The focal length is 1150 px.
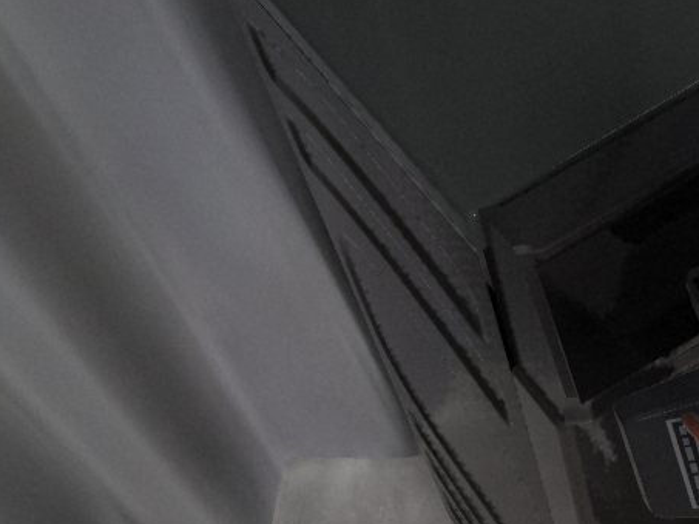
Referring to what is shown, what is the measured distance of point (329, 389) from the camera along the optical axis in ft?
4.27

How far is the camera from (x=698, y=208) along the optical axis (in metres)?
0.49

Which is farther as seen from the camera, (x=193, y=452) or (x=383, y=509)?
(x=383, y=509)

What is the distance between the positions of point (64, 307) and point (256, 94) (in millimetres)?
247

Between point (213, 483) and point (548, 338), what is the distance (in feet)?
2.64

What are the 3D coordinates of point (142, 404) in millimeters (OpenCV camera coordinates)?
(-200, 138, 1108)

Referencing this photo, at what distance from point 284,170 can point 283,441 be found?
19.07 inches

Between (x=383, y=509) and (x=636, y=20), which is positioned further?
(x=383, y=509)

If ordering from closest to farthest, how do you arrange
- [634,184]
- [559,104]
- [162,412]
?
[634,184] → [559,104] → [162,412]

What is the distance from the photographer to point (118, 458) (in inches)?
47.76

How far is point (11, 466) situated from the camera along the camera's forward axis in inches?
45.23

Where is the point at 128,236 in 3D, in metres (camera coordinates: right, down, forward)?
(-0.211, -0.024, 1.101)

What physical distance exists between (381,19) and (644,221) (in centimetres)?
18.9

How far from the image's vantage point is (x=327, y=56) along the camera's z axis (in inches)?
23.18

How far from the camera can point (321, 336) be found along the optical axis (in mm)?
1221

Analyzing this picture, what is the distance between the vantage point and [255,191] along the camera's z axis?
3.462ft

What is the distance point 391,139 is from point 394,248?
187mm

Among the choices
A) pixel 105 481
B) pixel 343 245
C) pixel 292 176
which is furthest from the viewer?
pixel 105 481

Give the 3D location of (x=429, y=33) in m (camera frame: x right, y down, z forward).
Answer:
(0.040, -0.114, 0.577)

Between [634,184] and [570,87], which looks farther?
[570,87]

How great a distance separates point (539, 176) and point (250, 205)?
0.60 metres

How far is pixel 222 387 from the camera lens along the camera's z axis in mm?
1285

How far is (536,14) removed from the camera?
564mm
